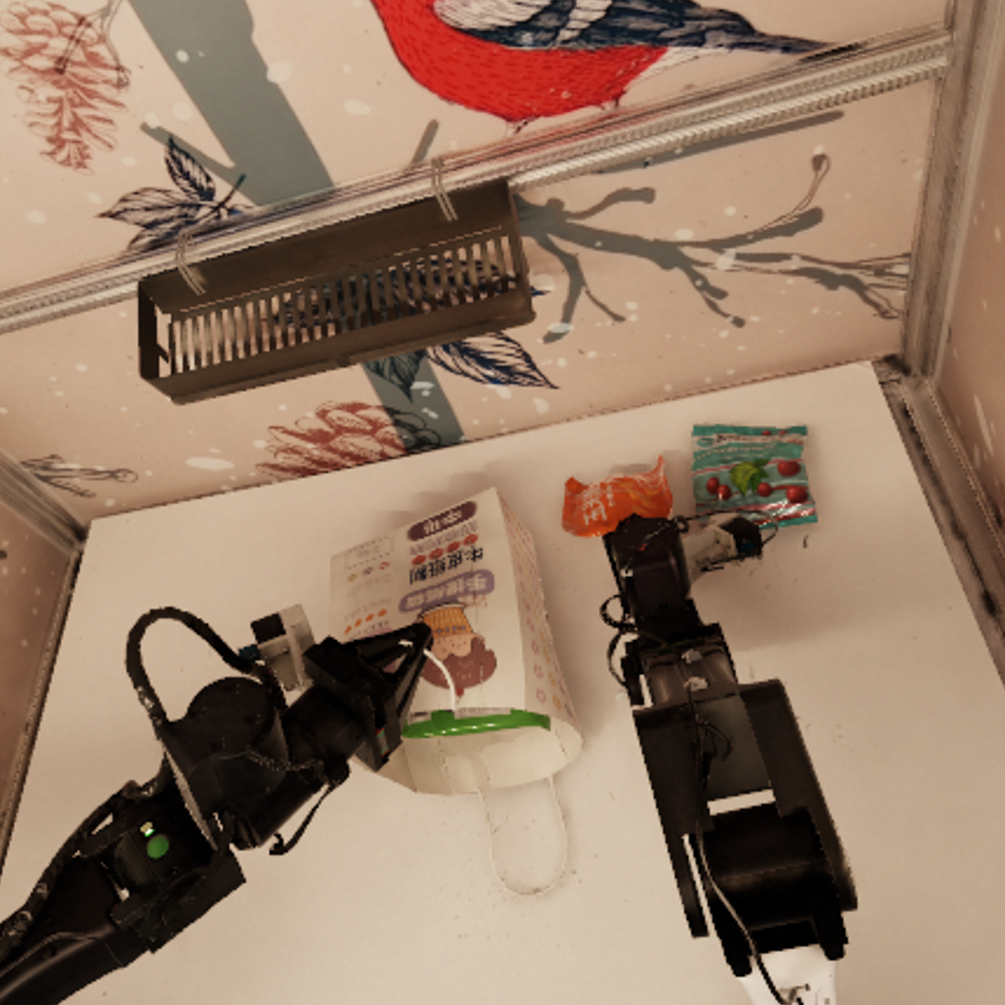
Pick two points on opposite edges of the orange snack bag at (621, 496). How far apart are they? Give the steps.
Real size ≈ 12.2 cm
Edge pixels: (562, 511), (667, 486)
Size in pixels = √((667 - 562)² + (511 - 486)²) = 108 px
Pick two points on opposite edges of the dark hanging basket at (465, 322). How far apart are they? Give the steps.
Real size ≈ 40.7 cm
Edge pixels: (138, 322), (520, 232)
Size in pixels = √((520 - 138)² + (322 - 232)²) = 392 px
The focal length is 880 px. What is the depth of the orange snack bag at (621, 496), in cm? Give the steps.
Depth = focal length × real size / size in pixels = 880 × 12.2 / 108 = 99.4 cm
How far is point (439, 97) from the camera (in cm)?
82.5
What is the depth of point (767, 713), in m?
0.515
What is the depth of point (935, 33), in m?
0.742
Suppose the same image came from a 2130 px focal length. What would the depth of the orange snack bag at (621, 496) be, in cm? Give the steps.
Depth = focal length × real size / size in pixels = 2130 × 12.2 / 108 = 240.6 cm
